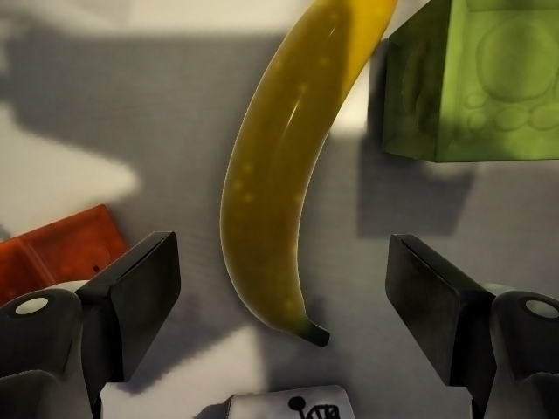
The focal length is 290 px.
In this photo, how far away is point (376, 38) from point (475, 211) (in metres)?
0.108

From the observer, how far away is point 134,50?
0.137 m

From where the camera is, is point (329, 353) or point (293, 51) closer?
point (293, 51)

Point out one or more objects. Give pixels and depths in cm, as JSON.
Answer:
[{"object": "yellow banana", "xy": [290, 148], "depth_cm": 11.2}]

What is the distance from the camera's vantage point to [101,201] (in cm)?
15.7

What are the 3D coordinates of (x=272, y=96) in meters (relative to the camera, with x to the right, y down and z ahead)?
(-0.003, -0.043, 0.110)

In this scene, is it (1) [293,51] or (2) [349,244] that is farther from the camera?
(2) [349,244]

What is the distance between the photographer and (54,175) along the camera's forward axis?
0.502ft

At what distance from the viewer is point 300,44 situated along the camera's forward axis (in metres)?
0.107

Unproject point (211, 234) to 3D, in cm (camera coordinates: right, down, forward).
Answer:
(-3.8, 1.4, 16.2)

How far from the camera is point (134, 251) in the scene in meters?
0.072

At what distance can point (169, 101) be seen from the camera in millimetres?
143

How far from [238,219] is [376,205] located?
0.260ft

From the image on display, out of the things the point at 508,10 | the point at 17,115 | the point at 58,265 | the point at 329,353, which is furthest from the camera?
the point at 329,353

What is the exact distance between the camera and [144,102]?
14.3cm

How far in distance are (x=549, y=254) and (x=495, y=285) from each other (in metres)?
0.148

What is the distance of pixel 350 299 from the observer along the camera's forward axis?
0.173 m

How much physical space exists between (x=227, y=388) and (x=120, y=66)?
0.199 metres
